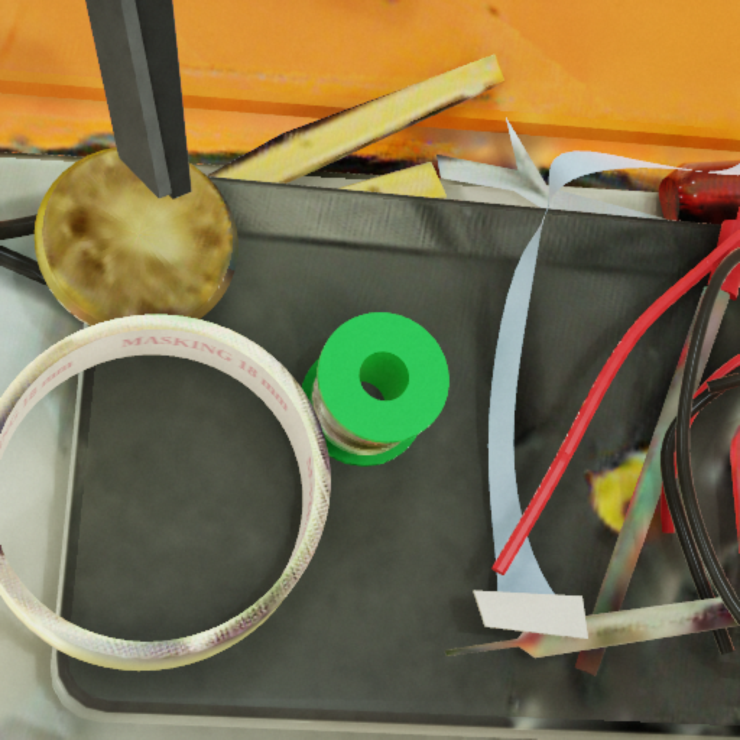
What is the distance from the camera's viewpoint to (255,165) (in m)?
0.522

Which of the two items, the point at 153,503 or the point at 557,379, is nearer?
the point at 153,503

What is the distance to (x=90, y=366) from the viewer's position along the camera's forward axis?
460 mm

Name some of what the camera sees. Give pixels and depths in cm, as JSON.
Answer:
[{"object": "pale blue flat ribbon", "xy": [508, 497], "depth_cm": 46.4}, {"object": "cream masking tape roll", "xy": [39, 382], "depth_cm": 44.1}, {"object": "long yellow strip", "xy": [390, 113], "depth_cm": 53.6}, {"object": "green solder wire spool", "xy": [356, 349], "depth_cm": 44.5}]

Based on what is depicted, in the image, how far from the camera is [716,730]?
469 millimetres

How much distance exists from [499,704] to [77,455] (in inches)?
5.03

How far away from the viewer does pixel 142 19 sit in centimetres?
34.8

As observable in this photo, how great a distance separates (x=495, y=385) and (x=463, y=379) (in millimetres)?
16

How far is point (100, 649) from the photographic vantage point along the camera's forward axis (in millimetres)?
421

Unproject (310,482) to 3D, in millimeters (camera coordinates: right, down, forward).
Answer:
(-15, 29, 450)

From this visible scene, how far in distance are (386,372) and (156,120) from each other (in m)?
0.120

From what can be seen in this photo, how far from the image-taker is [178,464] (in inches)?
18.04

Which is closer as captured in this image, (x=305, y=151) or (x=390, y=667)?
(x=390, y=667)

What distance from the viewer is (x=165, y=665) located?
437 millimetres

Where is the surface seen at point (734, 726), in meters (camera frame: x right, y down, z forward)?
(0.098, 0.095, 0.470)

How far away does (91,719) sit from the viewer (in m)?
0.466

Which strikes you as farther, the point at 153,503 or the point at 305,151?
the point at 305,151
